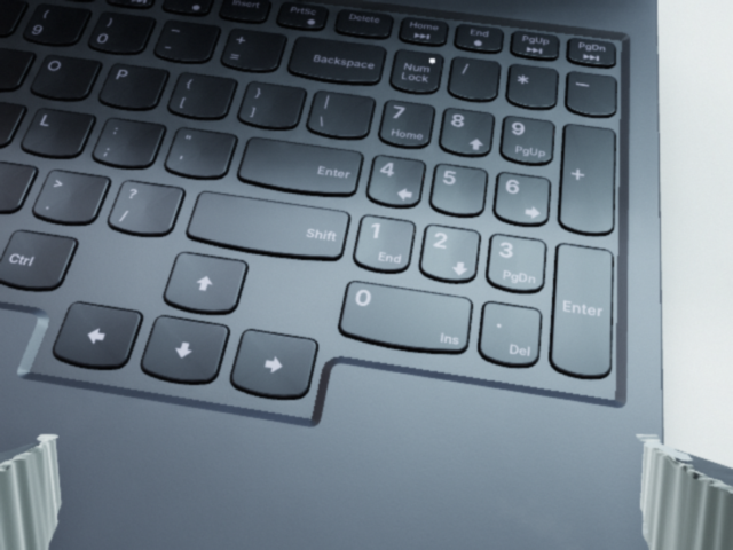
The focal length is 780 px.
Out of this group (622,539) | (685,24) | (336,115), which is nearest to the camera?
(622,539)

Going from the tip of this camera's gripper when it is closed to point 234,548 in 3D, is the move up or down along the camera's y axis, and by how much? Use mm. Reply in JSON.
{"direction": "down", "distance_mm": 23}

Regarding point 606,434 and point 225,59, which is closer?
point 606,434

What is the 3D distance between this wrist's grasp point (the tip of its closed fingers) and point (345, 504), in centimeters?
4.7

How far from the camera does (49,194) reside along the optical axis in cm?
19.2

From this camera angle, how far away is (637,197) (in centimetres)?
19.2

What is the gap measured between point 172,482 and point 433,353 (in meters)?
0.061

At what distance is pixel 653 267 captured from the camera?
0.182 metres

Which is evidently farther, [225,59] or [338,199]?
[225,59]

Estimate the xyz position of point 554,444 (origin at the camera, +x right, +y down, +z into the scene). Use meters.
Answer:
(0.039, 0.035, 0.162)

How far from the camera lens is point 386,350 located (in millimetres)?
173

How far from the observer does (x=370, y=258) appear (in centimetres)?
18.4

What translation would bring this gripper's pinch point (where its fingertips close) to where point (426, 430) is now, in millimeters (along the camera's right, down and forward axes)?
(15, 2, 52)

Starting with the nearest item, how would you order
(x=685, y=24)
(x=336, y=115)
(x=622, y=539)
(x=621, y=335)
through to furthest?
(x=622, y=539), (x=621, y=335), (x=336, y=115), (x=685, y=24)

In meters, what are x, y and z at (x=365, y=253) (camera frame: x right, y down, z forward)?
(0.000, -0.005, 0.184)

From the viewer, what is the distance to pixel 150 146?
0.655ft

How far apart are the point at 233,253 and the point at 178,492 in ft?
0.186

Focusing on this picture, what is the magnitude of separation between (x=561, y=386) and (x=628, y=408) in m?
0.014

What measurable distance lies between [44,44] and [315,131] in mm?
83

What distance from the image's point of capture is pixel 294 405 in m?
0.167

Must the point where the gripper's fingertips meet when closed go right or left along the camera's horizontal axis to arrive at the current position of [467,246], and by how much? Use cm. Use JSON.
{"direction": "right", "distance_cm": 2.6}

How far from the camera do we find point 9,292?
0.180 metres

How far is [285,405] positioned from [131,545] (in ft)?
0.134

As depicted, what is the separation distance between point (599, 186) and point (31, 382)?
0.459 feet

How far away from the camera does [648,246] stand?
18.5 centimetres

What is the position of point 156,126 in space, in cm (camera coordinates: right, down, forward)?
(-5.5, -3.8, 20.3)

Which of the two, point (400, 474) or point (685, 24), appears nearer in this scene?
point (400, 474)
